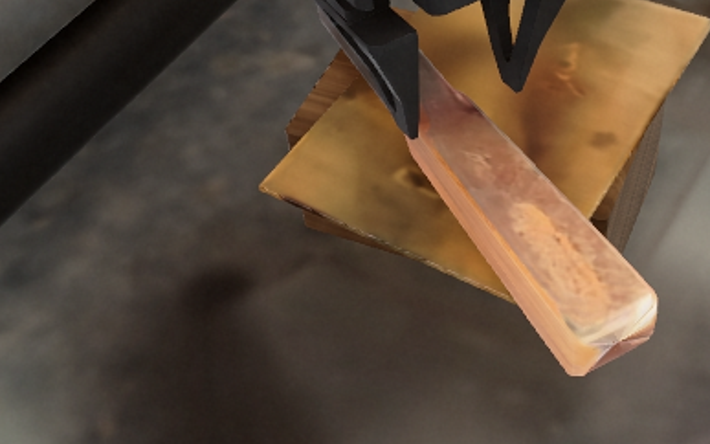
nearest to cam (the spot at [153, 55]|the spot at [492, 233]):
the spot at [492, 233]
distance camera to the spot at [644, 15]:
0.65 metres
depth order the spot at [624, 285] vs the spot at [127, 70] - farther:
the spot at [127, 70]
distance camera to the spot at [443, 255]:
0.55 metres
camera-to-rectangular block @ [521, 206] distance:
0.53 metres
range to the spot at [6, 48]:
0.60 metres
